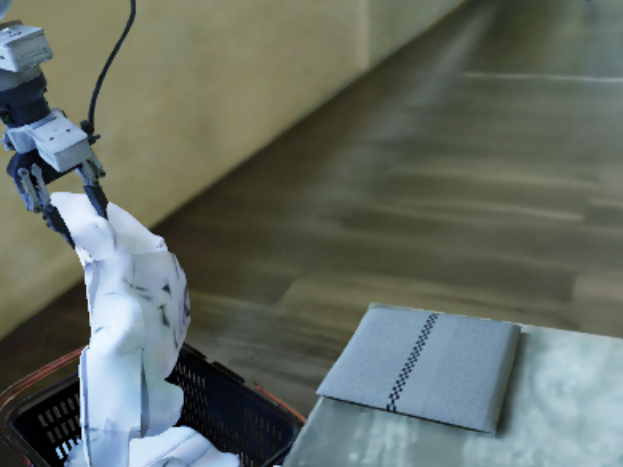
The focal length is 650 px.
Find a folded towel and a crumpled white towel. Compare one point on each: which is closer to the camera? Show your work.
Folded towel: pixel (382, 370), depth ≈ 55.6 cm
Crumpled white towel: pixel (157, 320), depth ≈ 83.9 cm
Compare the depths: 55.6 < 83.9
Closer: folded towel
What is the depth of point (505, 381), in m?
0.541
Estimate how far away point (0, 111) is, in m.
0.686
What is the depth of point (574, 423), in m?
0.509
